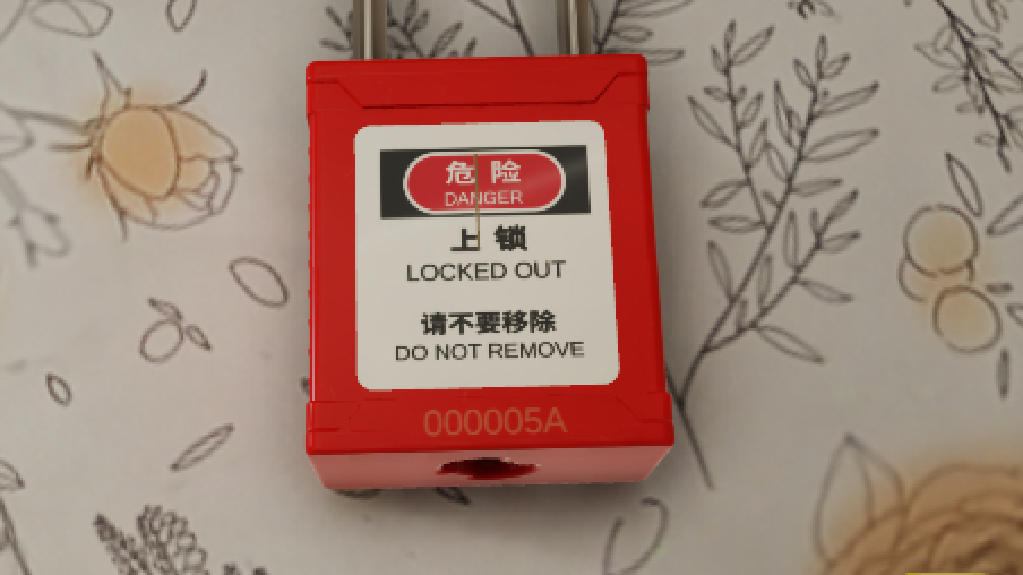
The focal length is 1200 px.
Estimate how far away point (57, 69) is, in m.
0.16
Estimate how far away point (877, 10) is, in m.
0.16
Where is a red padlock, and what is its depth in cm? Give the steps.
Position in the image: (453, 290)
Edge pixels: (310, 170), (651, 170)
Size in the image = 651 - 310 = 341 px
Actual size ≈ 3.7 cm
Distance from the camera = focal length * actual size / size in the image = 1200 * 3.7 / 341 = 13.0 cm
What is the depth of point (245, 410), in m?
0.14
